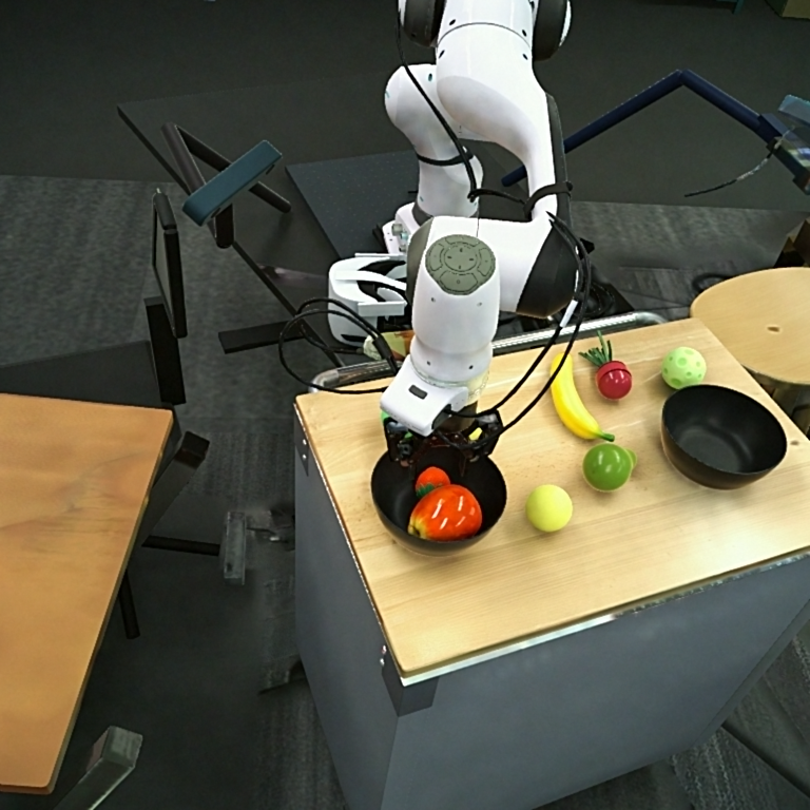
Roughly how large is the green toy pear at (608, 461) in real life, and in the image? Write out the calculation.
True size ≈ 6.6 cm
Edges: (595, 489), (617, 445)
Apparent size = √((617 − 595)² + (489 − 445)²) = 49 px
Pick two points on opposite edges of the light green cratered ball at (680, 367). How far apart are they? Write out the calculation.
True size ≈ 6.3 cm
Edges: (662, 372), (704, 362)
Apparent size = √((704 − 662)² + (372 − 362)²) = 43 px
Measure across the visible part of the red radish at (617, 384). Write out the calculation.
True size ≈ 4.8 cm
Edges: (598, 384), (631, 384)
Apparent size = 631 − 598 = 33 px
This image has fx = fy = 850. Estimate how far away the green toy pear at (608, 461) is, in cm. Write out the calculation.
Distance from the camera = focal length × true size ÷ apparent size = 850 × 6.6 ÷ 49 = 114.5 cm
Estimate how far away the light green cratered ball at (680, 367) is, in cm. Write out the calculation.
Distance from the camera = focal length × true size ÷ apparent size = 850 × 6.3 ÷ 43 = 124.5 cm
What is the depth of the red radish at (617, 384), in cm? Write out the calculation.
Distance from the camera = focal length × true size ÷ apparent size = 850 × 4.8 ÷ 33 = 123.6 cm
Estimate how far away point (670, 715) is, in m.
1.452
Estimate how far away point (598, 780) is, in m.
1.592
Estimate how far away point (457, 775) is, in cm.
126.7
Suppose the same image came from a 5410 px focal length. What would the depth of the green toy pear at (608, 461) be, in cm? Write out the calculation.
Distance from the camera = focal length × true size ÷ apparent size = 5410 × 6.6 ÷ 49 = 728.7 cm
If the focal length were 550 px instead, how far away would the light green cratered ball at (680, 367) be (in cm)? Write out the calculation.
Distance from the camera = focal length × true size ÷ apparent size = 550 × 6.3 ÷ 43 = 80.6 cm
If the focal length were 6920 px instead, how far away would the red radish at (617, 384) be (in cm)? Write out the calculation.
Distance from the camera = focal length × true size ÷ apparent size = 6920 × 4.8 ÷ 33 = 1006.5 cm
